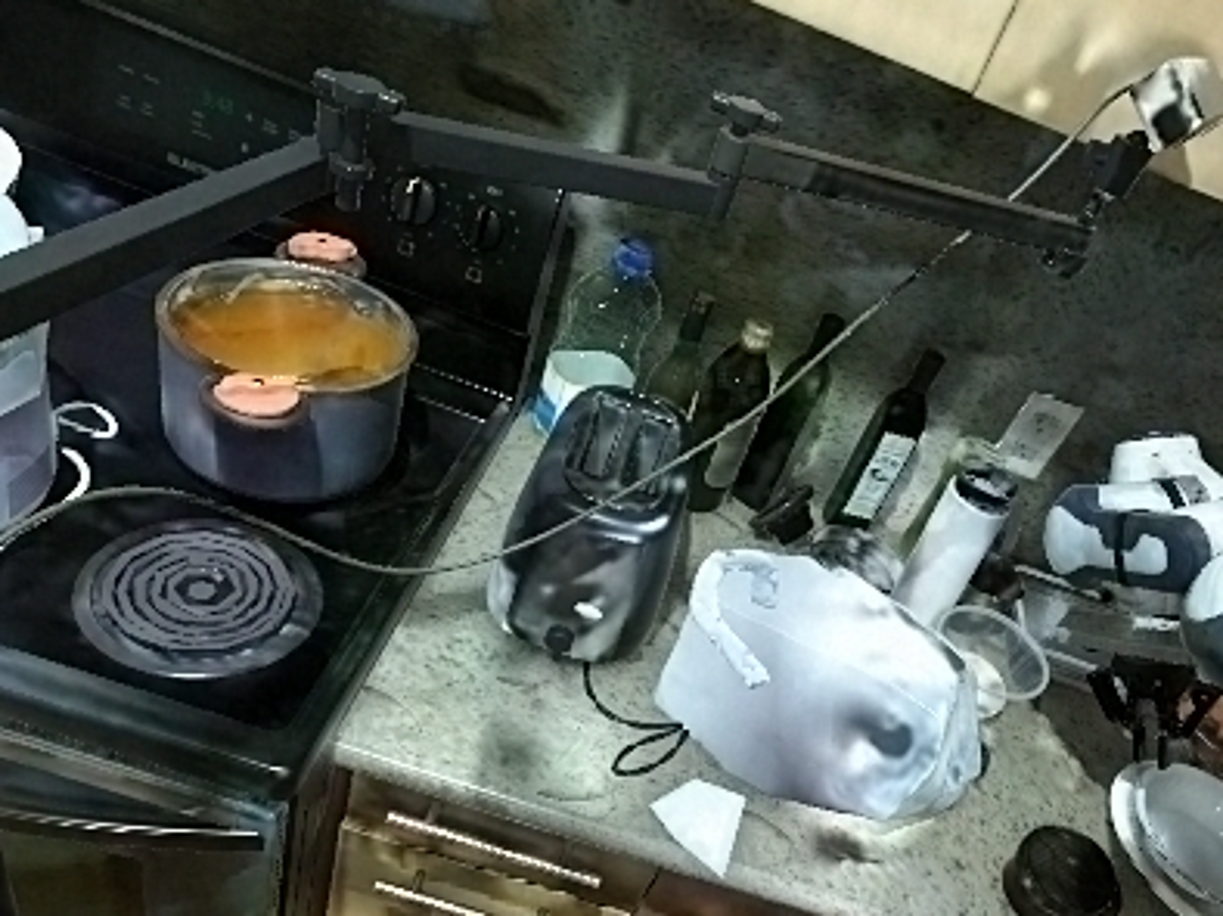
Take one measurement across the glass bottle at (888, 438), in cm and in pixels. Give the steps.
Real size ≈ 19.9 cm
Opposite edges: (844, 524), (914, 391)
Apparent size = √((914 - 844)² + (524 - 391)²) = 150 px
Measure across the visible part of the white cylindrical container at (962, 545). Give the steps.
Real size ≈ 7.4 cm
Opposite edges: (925, 524), (983, 557)
Apparent size = √((983 - 925)² + (557 - 524)²) = 67 px
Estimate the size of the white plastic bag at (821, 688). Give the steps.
Real size ≈ 30.9 cm
Opposite edges: (680, 635), (980, 748)
Apparent size = √((980 - 680)² + (748 - 635)²) = 321 px
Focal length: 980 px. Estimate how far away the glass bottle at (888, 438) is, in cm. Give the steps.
Depth = focal length × real size / apparent size = 980 × 19.9 / 150 = 130.0 cm
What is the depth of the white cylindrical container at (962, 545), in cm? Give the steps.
Depth = focal length × real size / apparent size = 980 × 7.4 / 67 = 108.2 cm
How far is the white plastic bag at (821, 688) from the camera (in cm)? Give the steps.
Depth = focal length × real size / apparent size = 980 × 30.9 / 321 = 94.3 cm
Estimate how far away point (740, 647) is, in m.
0.817
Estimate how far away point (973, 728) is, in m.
0.936
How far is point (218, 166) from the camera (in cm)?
102.6
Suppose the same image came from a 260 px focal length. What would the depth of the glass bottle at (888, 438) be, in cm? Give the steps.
Depth = focal length × real size / apparent size = 260 × 19.9 / 150 = 34.5 cm
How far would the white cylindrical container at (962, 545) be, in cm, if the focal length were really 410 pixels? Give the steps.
Depth = focal length × real size / apparent size = 410 × 7.4 / 67 = 45.3 cm
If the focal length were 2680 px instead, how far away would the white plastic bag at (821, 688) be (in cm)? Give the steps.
Depth = focal length × real size / apparent size = 2680 × 30.9 / 321 = 258.0 cm
